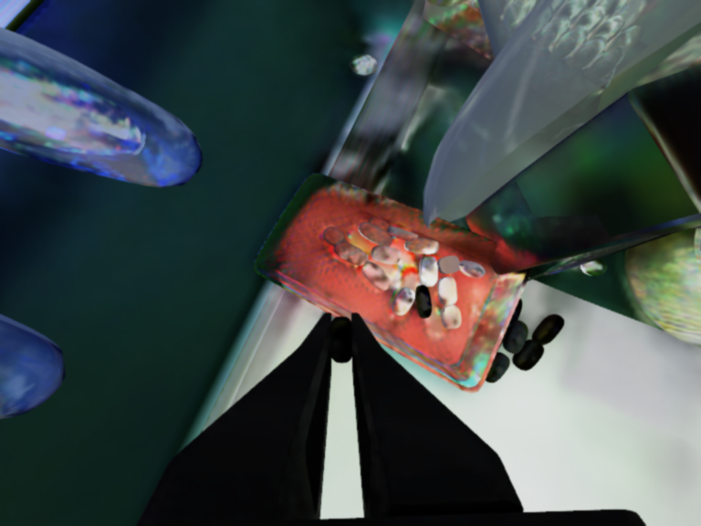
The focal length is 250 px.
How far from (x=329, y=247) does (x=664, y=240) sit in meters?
0.205

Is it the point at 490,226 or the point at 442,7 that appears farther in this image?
the point at 442,7

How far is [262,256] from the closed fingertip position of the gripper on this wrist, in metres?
0.071

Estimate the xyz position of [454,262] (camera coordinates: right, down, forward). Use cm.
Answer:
(6.7, 0.0, 16.2)

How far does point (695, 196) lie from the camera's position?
74 mm

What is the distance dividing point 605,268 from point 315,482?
206mm

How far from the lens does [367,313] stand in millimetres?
161

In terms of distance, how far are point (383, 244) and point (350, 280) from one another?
33 millimetres

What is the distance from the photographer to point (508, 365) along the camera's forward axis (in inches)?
5.92

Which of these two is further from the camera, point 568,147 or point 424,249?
point 424,249

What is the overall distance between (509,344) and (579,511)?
13.7cm

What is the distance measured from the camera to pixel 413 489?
0.118 ft

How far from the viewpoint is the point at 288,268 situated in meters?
0.167

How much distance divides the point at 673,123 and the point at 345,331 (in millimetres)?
128

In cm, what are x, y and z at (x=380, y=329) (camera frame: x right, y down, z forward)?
(1.9, 4.1, 15.7)

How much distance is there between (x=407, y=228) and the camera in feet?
0.569

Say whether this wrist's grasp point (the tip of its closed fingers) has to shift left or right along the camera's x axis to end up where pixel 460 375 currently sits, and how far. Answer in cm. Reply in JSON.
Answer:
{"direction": "right", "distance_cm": 6.8}

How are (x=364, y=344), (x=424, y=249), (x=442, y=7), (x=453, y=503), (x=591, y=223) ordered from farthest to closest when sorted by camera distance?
(x=442, y=7) → (x=424, y=249) → (x=591, y=223) → (x=364, y=344) → (x=453, y=503)

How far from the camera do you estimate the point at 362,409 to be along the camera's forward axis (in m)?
0.090

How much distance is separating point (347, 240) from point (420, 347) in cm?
8.3

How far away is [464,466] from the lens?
0.126 feet

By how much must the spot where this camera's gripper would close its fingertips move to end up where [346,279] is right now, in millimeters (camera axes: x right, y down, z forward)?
(1, -16, 51)

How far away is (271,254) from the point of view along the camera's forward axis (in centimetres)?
16.1

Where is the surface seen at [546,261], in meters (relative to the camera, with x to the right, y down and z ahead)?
(0.099, -0.001, 0.127)

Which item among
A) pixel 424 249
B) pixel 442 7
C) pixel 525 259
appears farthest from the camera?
pixel 442 7

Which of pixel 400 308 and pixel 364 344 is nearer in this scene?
pixel 364 344

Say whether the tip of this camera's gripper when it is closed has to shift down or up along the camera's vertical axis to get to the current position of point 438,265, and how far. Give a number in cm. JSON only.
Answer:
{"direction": "up", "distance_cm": 2.6}
